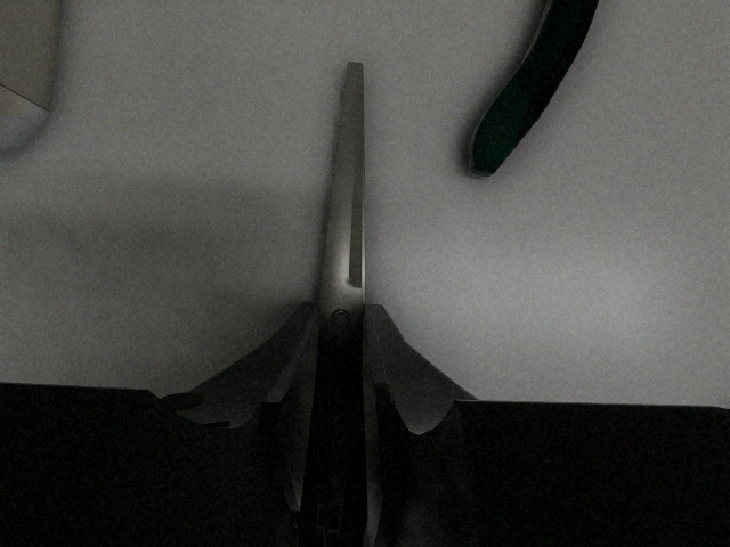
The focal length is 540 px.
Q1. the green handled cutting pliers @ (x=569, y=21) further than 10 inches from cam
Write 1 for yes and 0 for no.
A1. 0

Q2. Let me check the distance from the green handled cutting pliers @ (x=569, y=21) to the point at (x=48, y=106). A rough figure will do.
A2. ~6 inches

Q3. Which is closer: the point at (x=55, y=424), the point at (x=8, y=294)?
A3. The point at (x=55, y=424)

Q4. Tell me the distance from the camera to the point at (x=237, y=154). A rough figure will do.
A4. ~6 inches

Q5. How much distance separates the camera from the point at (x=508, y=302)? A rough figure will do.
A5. ~6 inches

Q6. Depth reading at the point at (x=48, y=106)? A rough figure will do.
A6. ~6 inches

